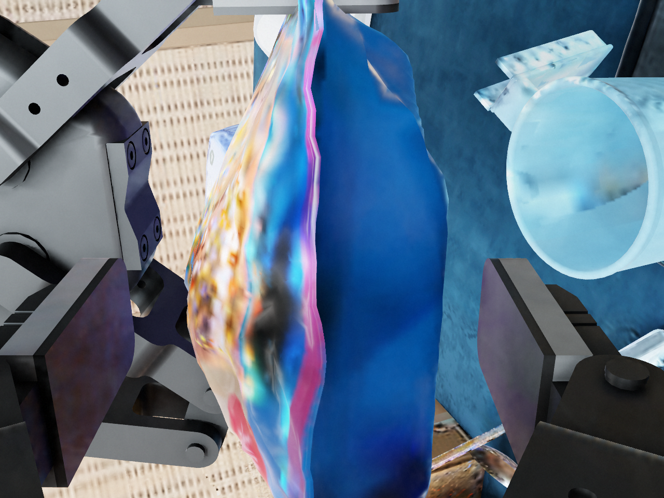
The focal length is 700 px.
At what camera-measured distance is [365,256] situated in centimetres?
11.0

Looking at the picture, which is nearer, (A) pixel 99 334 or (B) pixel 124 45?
(A) pixel 99 334

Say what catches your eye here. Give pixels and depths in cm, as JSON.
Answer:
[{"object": "light blue cup", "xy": [599, 174], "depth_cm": 30.8}, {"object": "blue snack bag", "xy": [355, 310], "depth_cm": 11.2}]

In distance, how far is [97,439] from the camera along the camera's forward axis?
185 millimetres

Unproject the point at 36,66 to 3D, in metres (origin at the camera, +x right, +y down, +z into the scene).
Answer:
(-0.059, -0.037, 0.140)

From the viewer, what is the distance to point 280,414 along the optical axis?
113mm

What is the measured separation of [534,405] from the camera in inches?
3.84

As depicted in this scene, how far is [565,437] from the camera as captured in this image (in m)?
0.07

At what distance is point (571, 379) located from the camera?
8.6 centimetres

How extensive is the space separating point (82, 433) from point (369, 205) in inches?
2.22

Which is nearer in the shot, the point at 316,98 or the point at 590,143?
the point at 316,98

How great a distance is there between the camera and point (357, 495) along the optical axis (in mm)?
121

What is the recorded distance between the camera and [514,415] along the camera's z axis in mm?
108

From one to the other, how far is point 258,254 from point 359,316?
1.9 cm

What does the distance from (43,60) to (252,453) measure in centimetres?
8.7

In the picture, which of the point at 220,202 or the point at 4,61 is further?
the point at 4,61

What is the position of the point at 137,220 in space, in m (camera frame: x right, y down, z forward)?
(-0.046, -0.007, 0.166)

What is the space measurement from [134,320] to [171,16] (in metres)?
0.07
